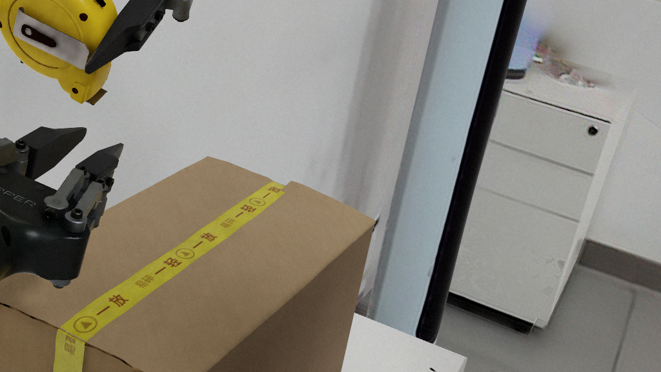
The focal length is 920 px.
Looking at this photo, would you say pixel [397, 185] is nearer to the camera than pixel [142, 26]? True or false? False
Does pixel [251, 214] appear deeper in the image than pixel [410, 165]? True or false? False
distance from camera to pixel [442, 157]? Roughly is fine. Don't use digits. One hundred sixty-one centimetres
For this image, determine the depth of pixel [414, 111]. Roughly is fine. Don't use digits. One hundred sixty-three centimetres
Camera-to-pixel [99, 12] range? Roughly is fine. Don't use digits. Forty-seven centimetres
